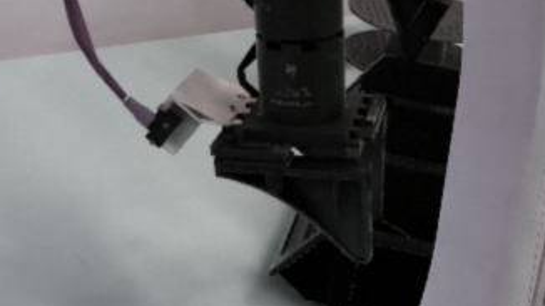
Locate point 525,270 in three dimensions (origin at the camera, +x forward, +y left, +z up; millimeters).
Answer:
(276, -88, -41)

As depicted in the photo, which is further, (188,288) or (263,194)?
(263,194)

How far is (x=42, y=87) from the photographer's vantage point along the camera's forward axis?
90.8cm

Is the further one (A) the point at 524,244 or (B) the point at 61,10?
(B) the point at 61,10

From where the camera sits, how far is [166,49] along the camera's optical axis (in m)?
1.04

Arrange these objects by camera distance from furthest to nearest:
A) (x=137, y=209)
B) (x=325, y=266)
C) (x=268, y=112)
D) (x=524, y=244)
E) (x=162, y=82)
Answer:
(x=162, y=82)
(x=137, y=209)
(x=325, y=266)
(x=268, y=112)
(x=524, y=244)

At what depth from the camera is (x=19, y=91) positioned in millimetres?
894

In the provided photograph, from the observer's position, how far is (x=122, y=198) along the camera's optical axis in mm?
732

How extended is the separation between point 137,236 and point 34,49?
40.6 centimetres

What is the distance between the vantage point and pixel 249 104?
55.9 centimetres

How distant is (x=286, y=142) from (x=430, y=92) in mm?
412

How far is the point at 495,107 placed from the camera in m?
0.27

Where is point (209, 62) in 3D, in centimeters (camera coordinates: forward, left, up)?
(102.2, 7.8, 11.2)

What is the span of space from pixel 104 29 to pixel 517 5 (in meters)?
0.84

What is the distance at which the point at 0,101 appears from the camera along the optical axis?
869 millimetres

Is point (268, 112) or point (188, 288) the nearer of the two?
point (268, 112)

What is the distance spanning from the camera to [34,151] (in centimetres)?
78.7

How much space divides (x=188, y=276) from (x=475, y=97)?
15.81 inches

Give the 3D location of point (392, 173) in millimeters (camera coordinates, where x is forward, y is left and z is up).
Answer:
(672, -100, -17)

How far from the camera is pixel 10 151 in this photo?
78.2 centimetres

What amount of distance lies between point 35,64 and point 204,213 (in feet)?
1.16

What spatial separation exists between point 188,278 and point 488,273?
38.9 centimetres

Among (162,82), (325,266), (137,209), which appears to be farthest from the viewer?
(162,82)
